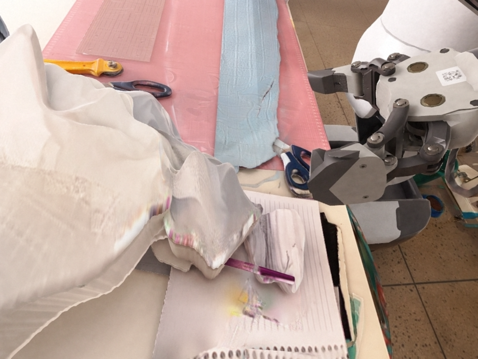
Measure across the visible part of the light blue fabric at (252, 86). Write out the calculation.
Real span ≈ 14.1 cm
Endpoints: (218, 84), (279, 88)
Apparent span = √((279 − 218)² + (88 − 84)²) = 61 px
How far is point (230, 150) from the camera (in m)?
0.414
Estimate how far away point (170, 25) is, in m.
0.607
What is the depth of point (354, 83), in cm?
21.8
